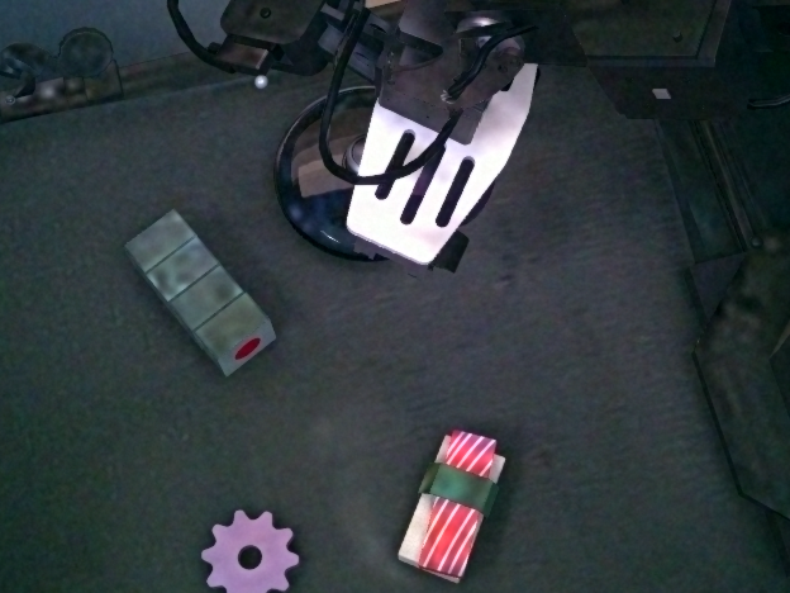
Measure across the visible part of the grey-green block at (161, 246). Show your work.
True size ≈ 3.9 cm
Edge pixels: (136, 268), (188, 225)
Apparent size = √((188 − 136)² + (268 − 225)²) = 67 px
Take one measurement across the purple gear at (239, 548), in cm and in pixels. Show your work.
True size ≈ 5.5 cm
Edge pixels: (214, 526), (287, 590)
Apparent size = √((287 − 214)² + (590 − 526)²) = 97 px
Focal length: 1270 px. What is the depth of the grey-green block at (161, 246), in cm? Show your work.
Distance = focal length × true size ÷ apparent size = 1270 × 3.9 ÷ 67 = 73.9 cm
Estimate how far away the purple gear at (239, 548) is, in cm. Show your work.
Distance = focal length × true size ÷ apparent size = 1270 × 5.5 ÷ 97 = 72.0 cm
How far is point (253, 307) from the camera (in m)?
0.719
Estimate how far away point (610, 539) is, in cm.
71.7
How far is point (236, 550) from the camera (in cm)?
70.3
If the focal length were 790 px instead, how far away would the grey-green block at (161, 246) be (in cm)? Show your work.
Distance = focal length × true size ÷ apparent size = 790 × 3.9 ÷ 67 = 46.0 cm
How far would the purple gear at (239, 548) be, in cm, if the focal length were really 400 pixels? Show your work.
Distance = focal length × true size ÷ apparent size = 400 × 5.5 ÷ 97 = 22.7 cm
